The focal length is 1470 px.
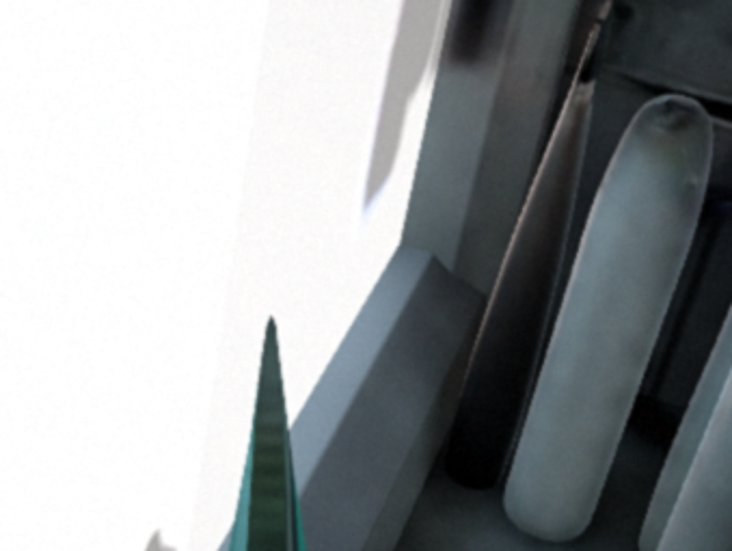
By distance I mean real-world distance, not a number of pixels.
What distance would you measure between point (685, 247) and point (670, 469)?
9.4cm

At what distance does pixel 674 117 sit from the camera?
0.493 meters

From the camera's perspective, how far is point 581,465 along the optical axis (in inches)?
21.83

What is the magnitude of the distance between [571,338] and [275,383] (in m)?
0.454

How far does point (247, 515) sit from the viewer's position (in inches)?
2.90

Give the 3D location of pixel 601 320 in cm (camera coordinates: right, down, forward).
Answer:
(8.1, 1.6, 51.7)

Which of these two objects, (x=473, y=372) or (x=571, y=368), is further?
(x=473, y=372)

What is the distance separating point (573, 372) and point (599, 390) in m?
0.011

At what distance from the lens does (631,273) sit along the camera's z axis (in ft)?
1.651

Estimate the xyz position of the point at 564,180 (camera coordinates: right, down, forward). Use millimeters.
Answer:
(68, -33, 513)

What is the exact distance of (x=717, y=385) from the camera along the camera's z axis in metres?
0.526

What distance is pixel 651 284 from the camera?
0.505m

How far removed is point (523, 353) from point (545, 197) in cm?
7.0

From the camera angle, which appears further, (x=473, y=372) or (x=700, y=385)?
(x=473, y=372)

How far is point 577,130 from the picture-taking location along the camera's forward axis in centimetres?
50.2

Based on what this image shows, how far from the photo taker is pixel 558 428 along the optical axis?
54.8 cm

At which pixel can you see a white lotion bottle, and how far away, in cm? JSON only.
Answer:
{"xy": [601, 381], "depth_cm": 53.1}
